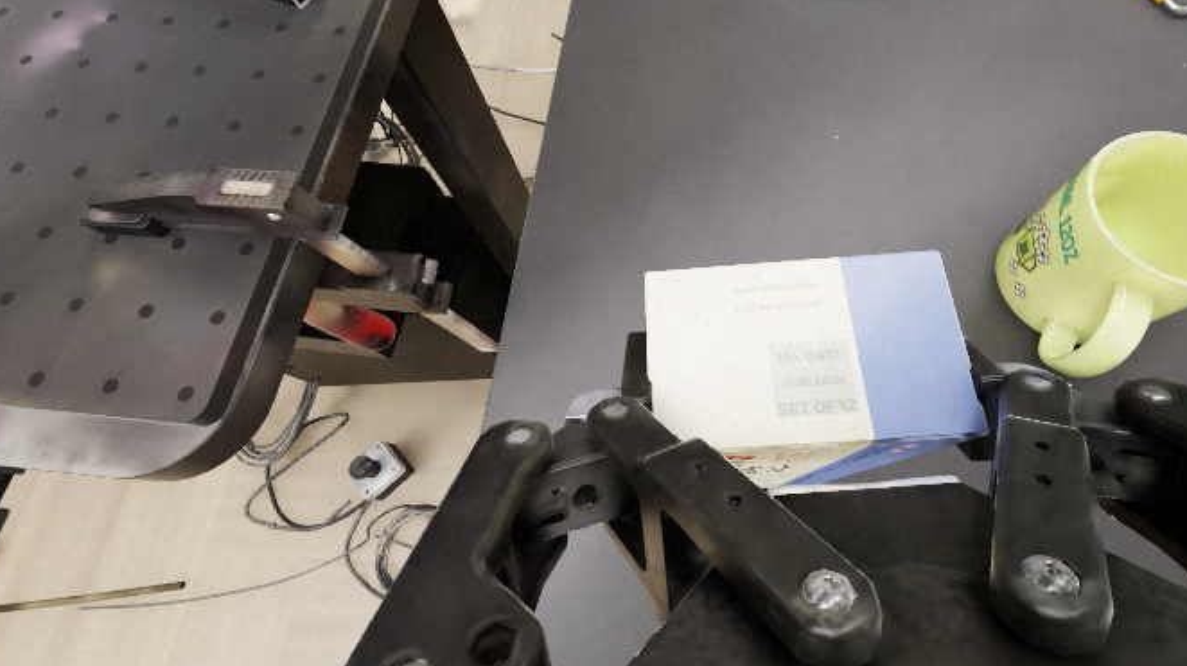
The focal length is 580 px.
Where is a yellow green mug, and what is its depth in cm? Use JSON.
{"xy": [1148, 210], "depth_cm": 33.5}
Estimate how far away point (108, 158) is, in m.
0.262
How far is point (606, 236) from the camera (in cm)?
38.9
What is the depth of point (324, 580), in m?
0.999
